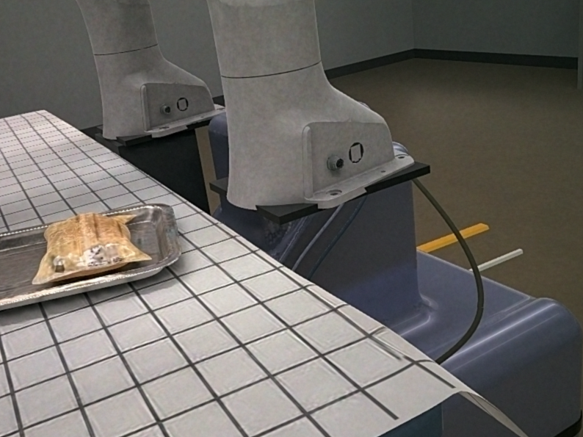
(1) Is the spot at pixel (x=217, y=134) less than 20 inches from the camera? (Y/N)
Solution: N
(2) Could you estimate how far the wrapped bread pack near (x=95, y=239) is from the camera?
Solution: Approximately 23.9 inches
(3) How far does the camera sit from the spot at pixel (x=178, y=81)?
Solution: Approximately 44.9 inches
